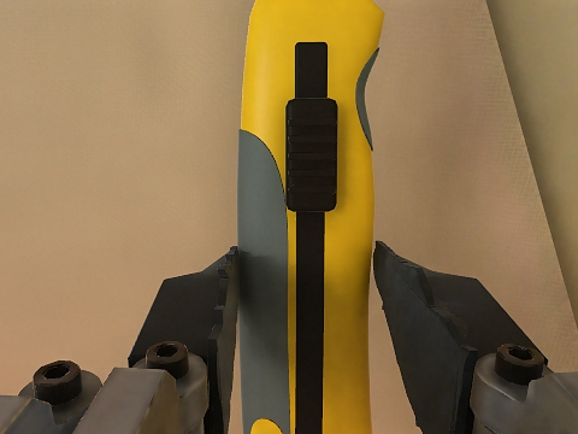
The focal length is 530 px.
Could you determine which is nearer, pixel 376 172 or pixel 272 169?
pixel 272 169

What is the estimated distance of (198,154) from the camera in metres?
0.183

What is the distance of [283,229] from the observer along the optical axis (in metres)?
0.115

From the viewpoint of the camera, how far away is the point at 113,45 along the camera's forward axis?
17.7 cm

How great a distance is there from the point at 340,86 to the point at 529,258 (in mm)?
117

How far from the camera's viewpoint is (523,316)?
19.6cm

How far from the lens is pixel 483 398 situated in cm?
6.7

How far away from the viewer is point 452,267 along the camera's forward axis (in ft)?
0.631

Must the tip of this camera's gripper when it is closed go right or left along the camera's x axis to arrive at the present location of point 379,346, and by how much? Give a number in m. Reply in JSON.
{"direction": "right", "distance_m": 0.029}

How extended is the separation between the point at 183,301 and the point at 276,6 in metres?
0.066

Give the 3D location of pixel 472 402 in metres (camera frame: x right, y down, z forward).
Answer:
(0.024, 0.024, 0.069)

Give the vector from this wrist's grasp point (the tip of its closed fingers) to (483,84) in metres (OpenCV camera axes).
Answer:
(0.062, -0.054, 0.051)

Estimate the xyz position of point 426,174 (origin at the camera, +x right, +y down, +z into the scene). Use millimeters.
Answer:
(48, -15, 187)

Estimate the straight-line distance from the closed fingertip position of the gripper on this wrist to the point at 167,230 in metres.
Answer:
0.072

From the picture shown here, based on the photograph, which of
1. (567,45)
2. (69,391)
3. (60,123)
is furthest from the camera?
(567,45)

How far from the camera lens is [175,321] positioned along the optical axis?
0.082 meters

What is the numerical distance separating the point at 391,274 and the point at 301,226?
0.022 meters

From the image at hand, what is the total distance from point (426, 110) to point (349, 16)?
80mm

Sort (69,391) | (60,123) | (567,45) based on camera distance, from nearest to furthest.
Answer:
(69,391)
(60,123)
(567,45)

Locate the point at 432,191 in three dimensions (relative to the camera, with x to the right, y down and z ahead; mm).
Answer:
(51, -9, 188)

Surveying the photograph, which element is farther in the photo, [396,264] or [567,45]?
[567,45]

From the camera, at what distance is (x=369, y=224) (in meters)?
0.119

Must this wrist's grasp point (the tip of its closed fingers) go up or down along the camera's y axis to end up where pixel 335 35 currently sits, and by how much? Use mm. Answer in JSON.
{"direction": "up", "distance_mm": 48}

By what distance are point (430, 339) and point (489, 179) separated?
0.387 ft

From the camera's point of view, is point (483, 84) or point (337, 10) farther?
point (483, 84)

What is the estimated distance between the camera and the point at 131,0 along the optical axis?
175 mm
